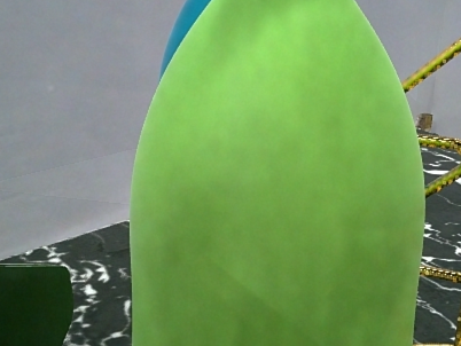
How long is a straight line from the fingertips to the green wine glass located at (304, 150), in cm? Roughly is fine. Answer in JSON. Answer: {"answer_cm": 2}
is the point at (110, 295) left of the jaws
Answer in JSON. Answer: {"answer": true}
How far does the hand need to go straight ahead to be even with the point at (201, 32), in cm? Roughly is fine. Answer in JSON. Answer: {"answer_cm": 4}
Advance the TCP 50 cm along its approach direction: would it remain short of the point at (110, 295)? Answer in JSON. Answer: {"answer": false}
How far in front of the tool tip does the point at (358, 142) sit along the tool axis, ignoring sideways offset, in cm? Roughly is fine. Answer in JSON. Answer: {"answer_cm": 2}
